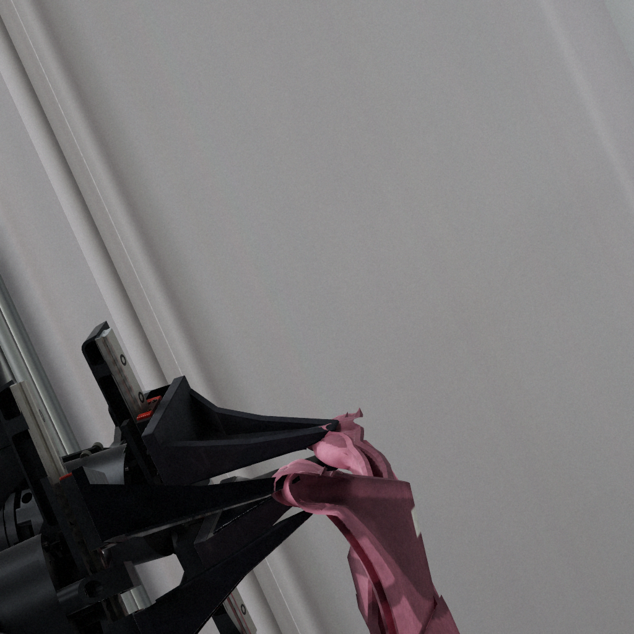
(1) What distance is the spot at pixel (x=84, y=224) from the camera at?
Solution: 1.68 meters
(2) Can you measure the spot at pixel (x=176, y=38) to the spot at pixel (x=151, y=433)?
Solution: 1.00 meters
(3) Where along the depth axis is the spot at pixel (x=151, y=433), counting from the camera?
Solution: 0.73 meters
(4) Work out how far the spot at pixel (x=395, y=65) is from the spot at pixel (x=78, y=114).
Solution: 0.33 meters
